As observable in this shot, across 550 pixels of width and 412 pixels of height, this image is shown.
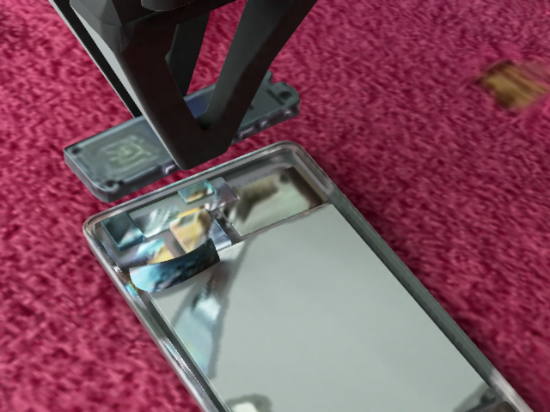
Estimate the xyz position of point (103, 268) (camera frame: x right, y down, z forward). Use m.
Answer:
(-0.049, 0.018, 0.432)

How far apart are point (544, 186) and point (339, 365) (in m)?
0.10

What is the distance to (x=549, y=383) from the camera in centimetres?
40.3

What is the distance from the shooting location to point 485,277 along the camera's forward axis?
1.401 ft

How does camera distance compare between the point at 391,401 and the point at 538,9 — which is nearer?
the point at 391,401

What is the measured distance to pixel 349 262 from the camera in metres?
0.42

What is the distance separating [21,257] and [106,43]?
11.5 cm

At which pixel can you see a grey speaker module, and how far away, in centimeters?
(131, 166), 40.6 centimeters

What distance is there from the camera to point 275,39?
0.38 meters

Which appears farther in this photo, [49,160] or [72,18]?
[49,160]

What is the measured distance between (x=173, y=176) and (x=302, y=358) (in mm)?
85

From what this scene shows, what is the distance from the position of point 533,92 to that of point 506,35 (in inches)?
1.22

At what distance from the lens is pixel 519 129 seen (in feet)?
1.57

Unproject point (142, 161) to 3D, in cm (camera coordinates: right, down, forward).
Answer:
(-3.6, -1.2, 40.7)

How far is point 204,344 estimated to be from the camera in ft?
1.32

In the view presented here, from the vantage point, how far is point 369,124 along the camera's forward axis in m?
0.47

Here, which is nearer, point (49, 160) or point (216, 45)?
point (49, 160)

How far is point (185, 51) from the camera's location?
1.362 ft
